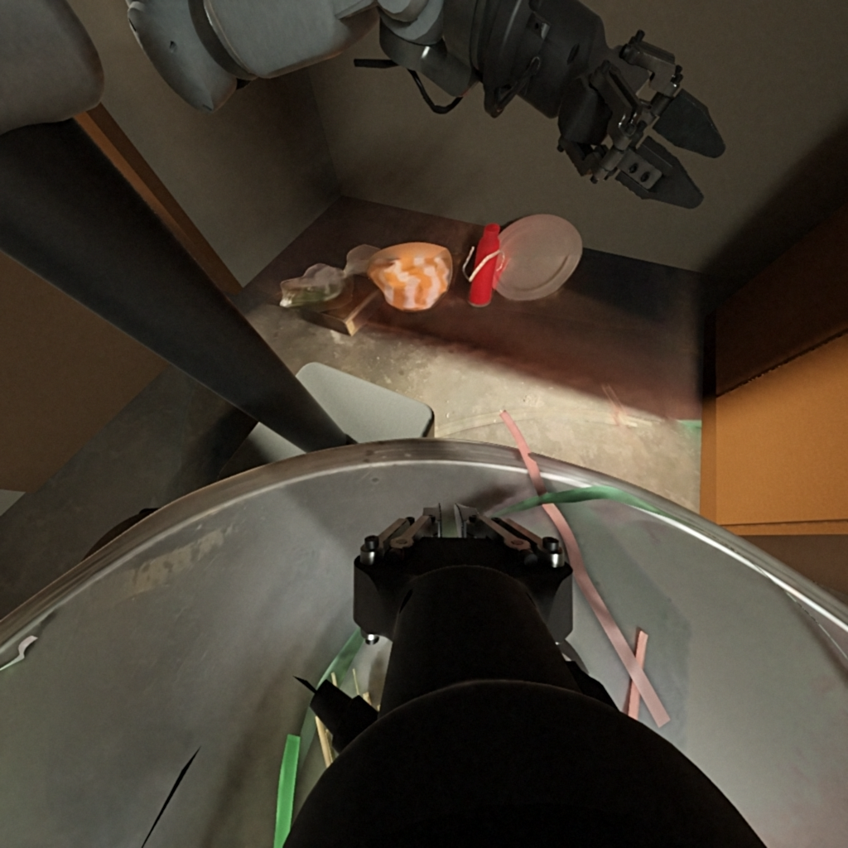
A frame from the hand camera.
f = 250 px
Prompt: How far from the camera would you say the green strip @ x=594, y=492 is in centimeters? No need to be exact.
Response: That's 24 cm.

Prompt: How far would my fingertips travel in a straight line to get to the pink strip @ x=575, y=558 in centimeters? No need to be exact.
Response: About 13 cm from the pink strip @ x=575, y=558.

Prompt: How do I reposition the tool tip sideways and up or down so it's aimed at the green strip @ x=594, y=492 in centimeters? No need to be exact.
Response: Just 14 cm to the right and 1 cm up.

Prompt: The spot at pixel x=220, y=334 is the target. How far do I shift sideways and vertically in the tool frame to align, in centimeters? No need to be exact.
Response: To line the gripper up with the spot at pixel x=220, y=334 in its own frame, it should move 32 cm to the left and 21 cm up.

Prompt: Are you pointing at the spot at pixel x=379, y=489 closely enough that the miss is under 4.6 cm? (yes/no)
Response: No.

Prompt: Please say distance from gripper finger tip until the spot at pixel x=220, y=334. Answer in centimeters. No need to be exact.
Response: Close to 40 cm.

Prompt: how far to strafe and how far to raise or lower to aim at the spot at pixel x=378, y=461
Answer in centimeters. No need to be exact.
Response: Shift 7 cm to the left and 3 cm up.

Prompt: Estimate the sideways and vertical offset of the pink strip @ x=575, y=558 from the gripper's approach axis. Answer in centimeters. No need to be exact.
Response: To line the gripper up with the pink strip @ x=575, y=558 in its own frame, it should move 12 cm to the right and 5 cm down.

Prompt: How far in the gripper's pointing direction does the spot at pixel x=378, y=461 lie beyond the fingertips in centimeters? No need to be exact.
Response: 5 cm.

